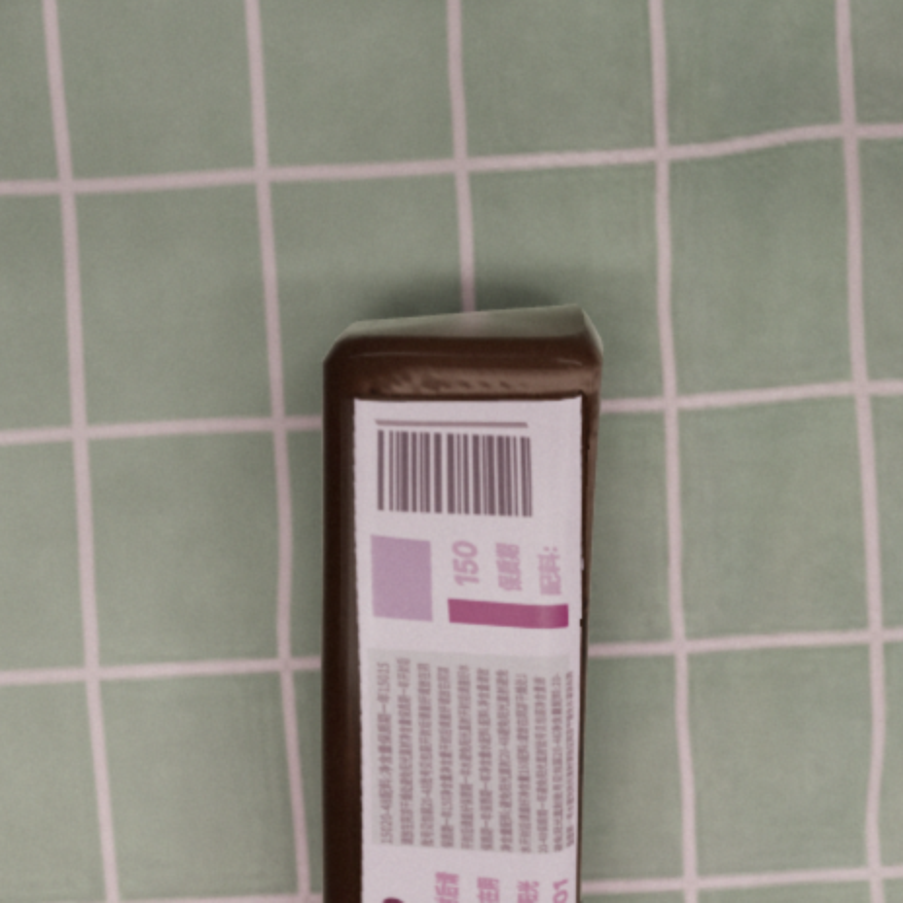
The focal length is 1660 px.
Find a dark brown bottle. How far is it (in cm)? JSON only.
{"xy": [462, 405], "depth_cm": 28.5}
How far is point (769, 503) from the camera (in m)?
0.33
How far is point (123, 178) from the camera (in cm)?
32.9
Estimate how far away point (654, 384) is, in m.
0.33
